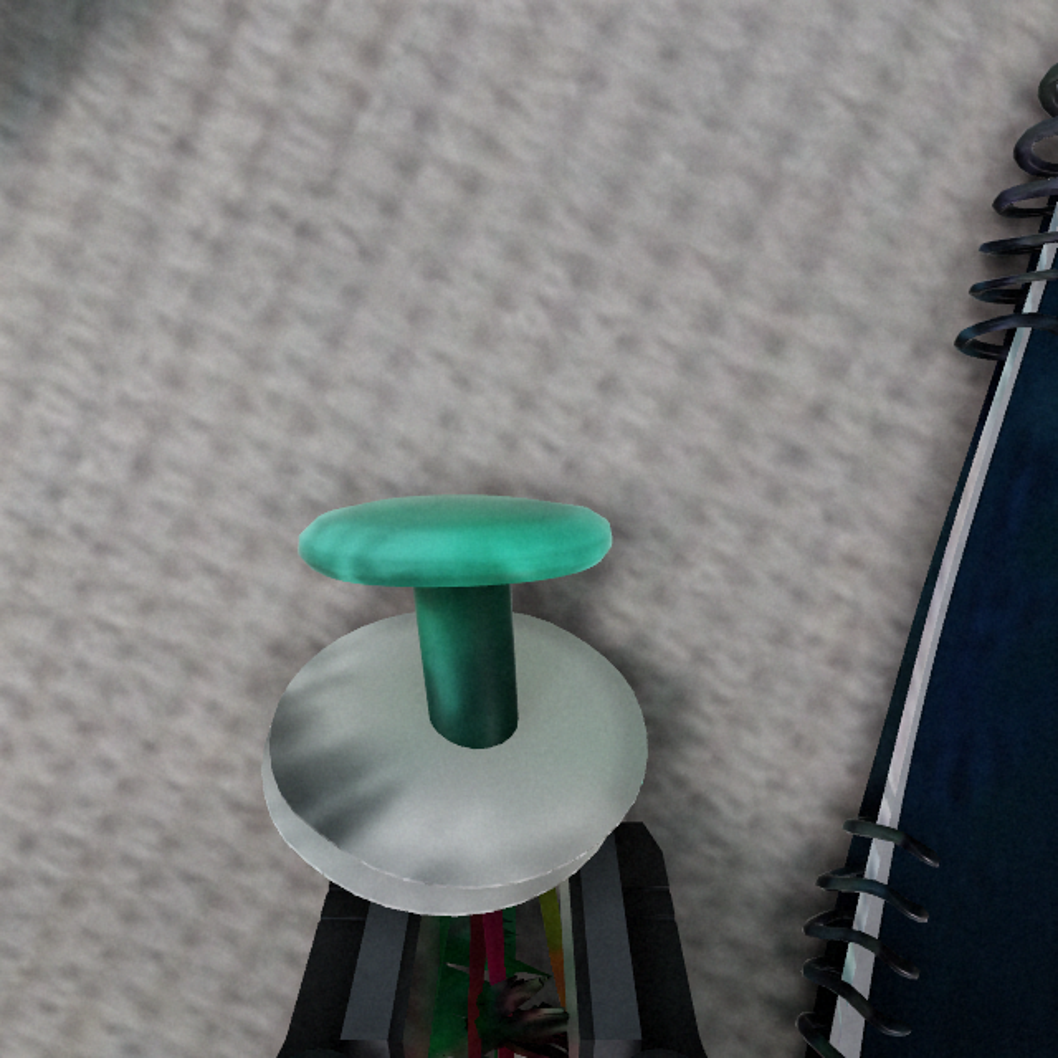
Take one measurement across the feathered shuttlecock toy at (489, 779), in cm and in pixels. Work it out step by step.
True span ~ 4.8 cm
Endpoints: (266, 742), (634, 803)
Span in pixels = sqrt((634 - 266)**2 + (803 - 742)**2) = 373 px
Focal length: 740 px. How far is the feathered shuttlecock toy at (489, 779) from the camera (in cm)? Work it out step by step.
Depth = focal length * true span / span in pixels = 740 * 4.8 / 373 = 9.5 cm
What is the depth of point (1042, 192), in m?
0.11
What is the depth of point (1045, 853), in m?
0.12
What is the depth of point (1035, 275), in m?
0.11
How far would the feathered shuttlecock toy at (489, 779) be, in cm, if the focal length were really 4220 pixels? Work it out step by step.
Depth = focal length * true span / span in pixels = 4220 * 4.8 / 373 = 54.3 cm
